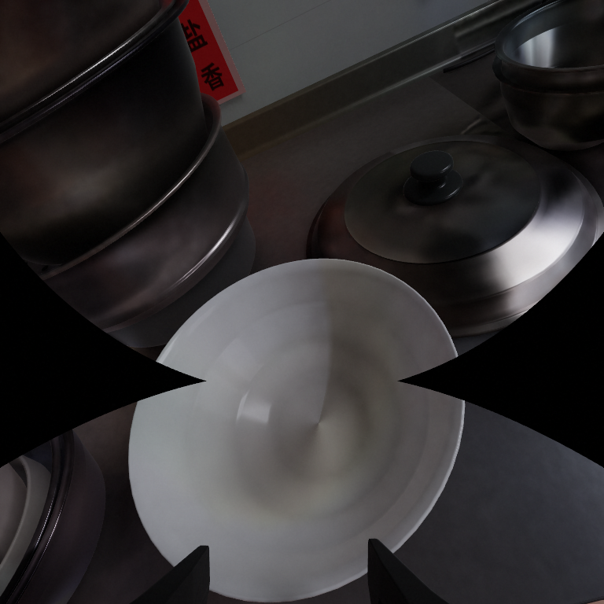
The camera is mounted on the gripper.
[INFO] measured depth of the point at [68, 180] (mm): 211
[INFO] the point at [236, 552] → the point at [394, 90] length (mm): 621
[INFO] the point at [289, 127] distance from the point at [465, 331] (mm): 449
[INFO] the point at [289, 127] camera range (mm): 568
